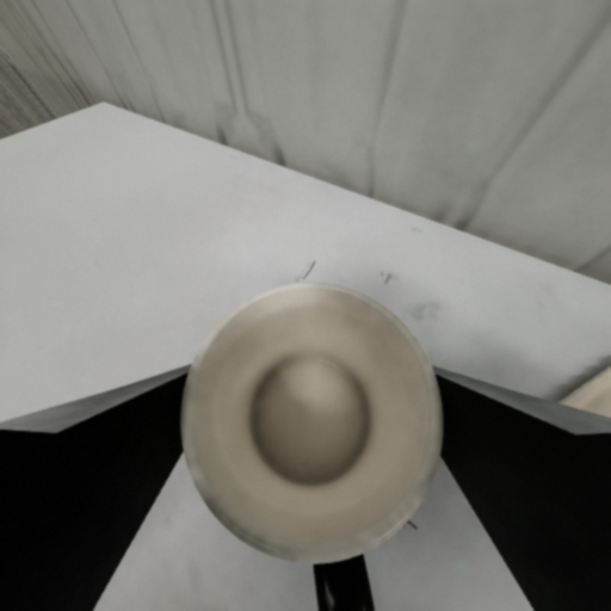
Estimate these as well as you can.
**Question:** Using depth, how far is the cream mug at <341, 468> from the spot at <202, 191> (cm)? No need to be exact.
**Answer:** 29 cm

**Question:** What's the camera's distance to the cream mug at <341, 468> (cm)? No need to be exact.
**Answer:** 11 cm

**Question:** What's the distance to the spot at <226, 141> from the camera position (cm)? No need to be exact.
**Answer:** 31 cm

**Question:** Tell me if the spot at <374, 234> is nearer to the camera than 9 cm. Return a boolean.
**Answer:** false

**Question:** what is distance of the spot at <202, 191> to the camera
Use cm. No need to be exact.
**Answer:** 25 cm

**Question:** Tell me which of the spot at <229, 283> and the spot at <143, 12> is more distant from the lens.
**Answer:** the spot at <143, 12>

